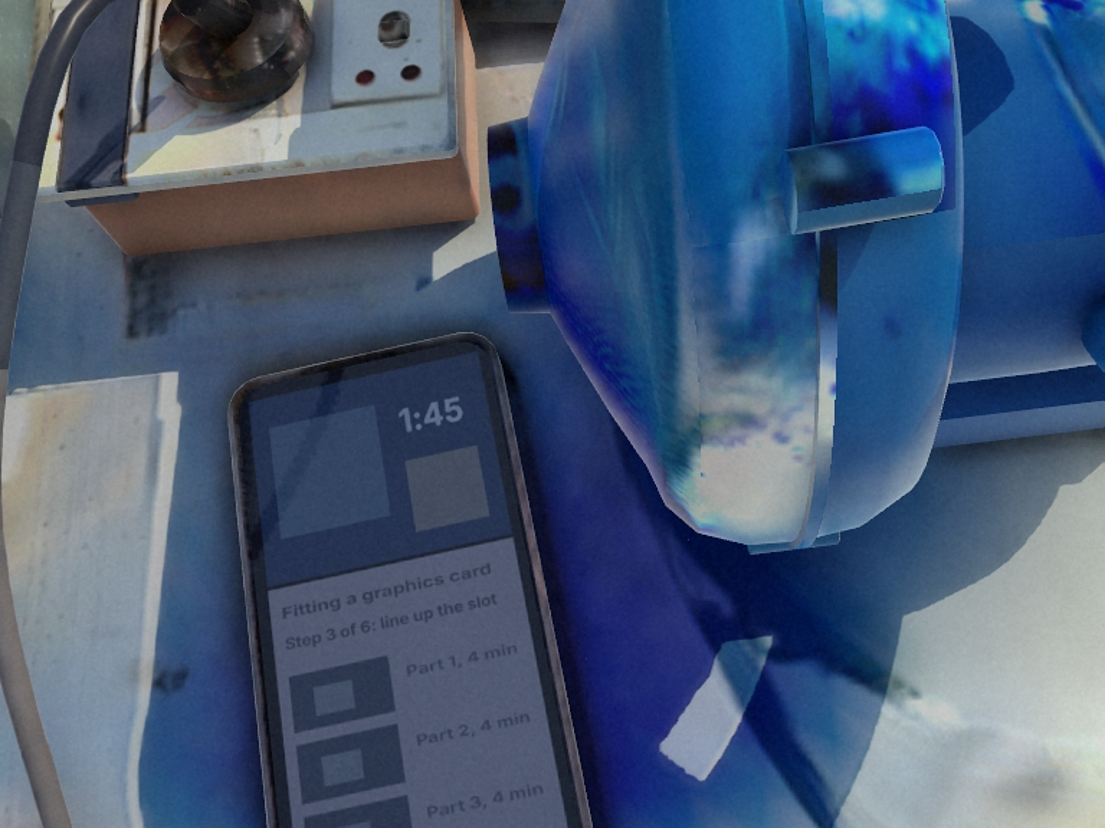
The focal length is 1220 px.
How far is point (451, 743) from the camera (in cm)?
28.9
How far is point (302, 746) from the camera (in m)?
0.292
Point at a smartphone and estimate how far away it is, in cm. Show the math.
Position in the image: (410, 621)
Opposite edges: (249, 634), (543, 576)
Size in the image = √((543 − 249)² + (634 − 576)²) = 300 px
Actual size ≈ 7.5 cm
Distance = focal length × actual size / size in the image = 1220 × 7.5 / 300 = 30.5 cm
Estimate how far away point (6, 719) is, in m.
0.313
